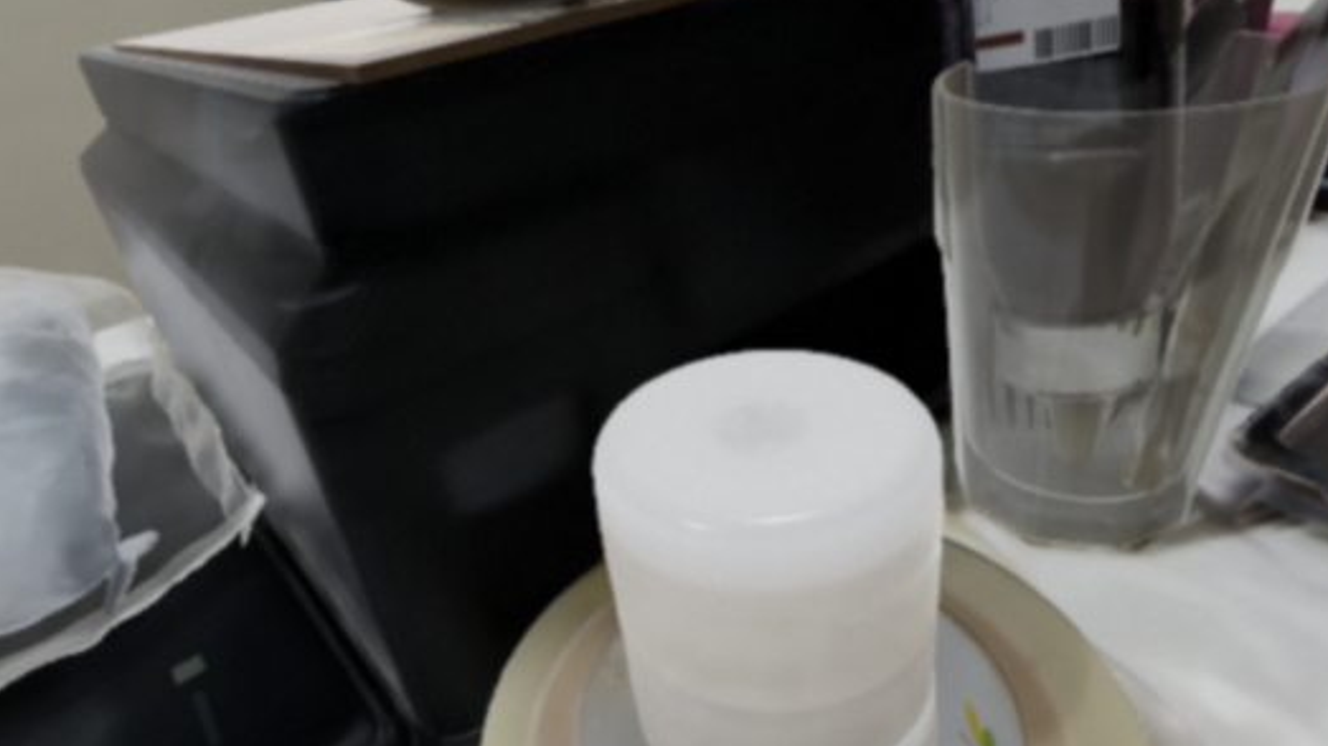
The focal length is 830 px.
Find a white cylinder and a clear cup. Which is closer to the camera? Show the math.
White cylinder: at (808, 600), depth ≈ 10.8 cm
Clear cup: at (1060, 260), depth ≈ 18.5 cm
Comparison: 10.8 < 18.5
Closer: white cylinder
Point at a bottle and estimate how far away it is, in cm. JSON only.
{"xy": [1070, 1], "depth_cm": 18.3}
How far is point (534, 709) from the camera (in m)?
0.156
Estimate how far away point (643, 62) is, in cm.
17.6
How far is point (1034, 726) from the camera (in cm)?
13.8
